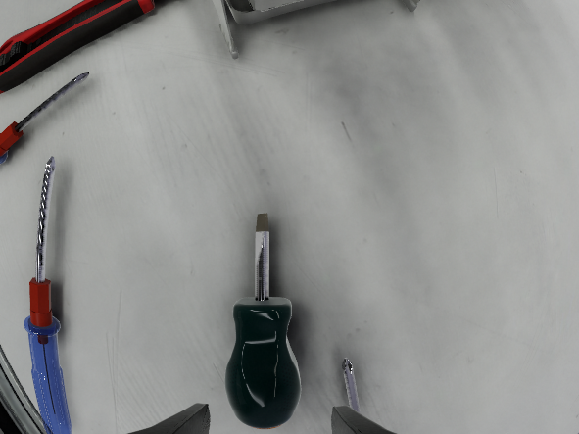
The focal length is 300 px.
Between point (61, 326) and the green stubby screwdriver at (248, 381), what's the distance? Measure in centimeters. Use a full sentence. As the crow flies, point (61, 326) to the green stubby screwdriver at (248, 381) is 12.3cm.
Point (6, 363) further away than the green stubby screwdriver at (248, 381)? Yes.
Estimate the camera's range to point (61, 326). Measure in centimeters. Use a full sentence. Point (61, 326) is at a depth of 13.2cm.
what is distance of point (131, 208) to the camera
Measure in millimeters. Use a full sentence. Relative to the camera, point (131, 208) sits at a depth of 133mm.
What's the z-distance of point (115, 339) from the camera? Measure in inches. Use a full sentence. Along the camera's viewing axis, point (115, 339) is 5.3in out.
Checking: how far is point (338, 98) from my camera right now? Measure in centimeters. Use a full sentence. From the viewpoint of this photo, point (338, 98) is 13.6cm away.
